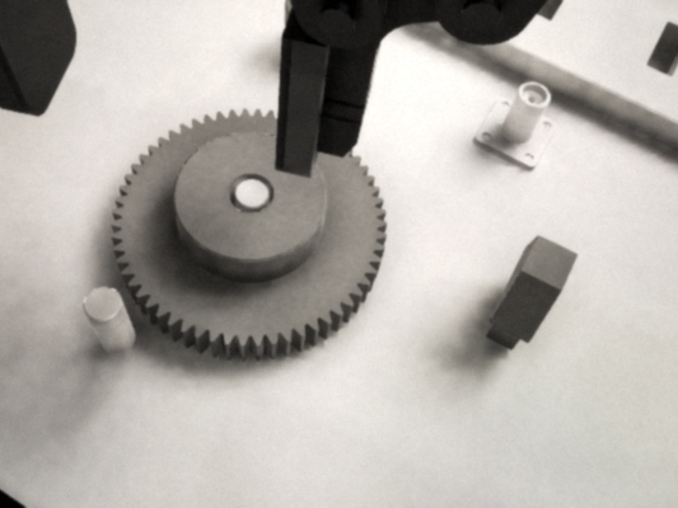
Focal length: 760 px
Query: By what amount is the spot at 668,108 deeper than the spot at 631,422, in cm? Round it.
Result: Around 3 centimetres
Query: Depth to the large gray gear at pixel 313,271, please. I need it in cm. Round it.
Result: Around 17 centimetres
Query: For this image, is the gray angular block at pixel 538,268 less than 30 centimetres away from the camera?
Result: Yes
